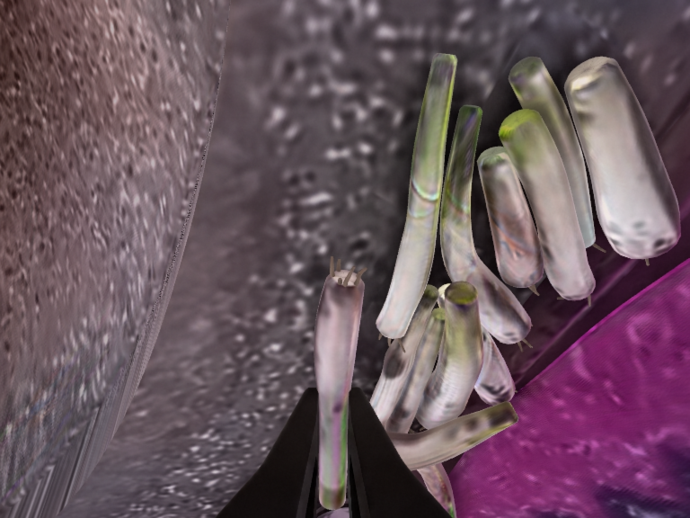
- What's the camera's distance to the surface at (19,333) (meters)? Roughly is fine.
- 0.21 m
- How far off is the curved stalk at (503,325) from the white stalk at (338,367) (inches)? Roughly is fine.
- 2 in
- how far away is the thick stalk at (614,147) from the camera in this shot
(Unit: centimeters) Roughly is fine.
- 9 cm
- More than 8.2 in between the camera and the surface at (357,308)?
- no
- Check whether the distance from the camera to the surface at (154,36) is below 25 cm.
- yes
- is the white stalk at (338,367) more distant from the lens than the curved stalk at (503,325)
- no
